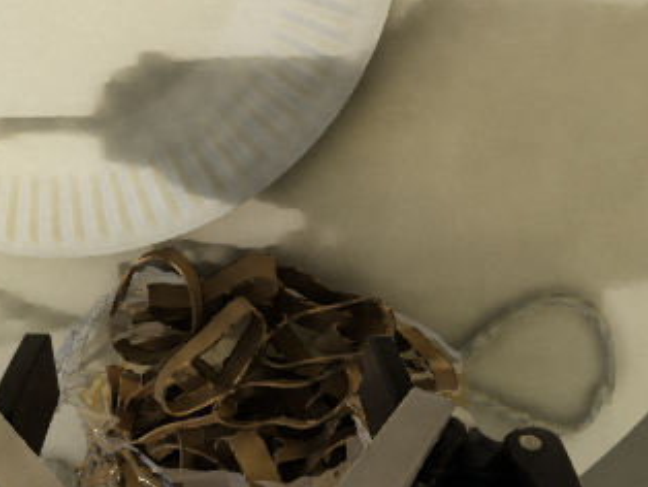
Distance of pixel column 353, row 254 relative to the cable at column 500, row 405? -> 12.8cm
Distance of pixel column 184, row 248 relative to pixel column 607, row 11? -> 18.9cm
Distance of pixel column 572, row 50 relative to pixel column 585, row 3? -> 1.9cm
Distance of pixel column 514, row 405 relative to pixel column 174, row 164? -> 22.6cm
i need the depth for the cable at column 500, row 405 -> 31.4cm
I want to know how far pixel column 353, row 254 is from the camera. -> 25.5cm
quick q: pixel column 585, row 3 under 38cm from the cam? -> yes
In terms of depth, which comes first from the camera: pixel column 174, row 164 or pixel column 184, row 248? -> pixel column 174, row 164
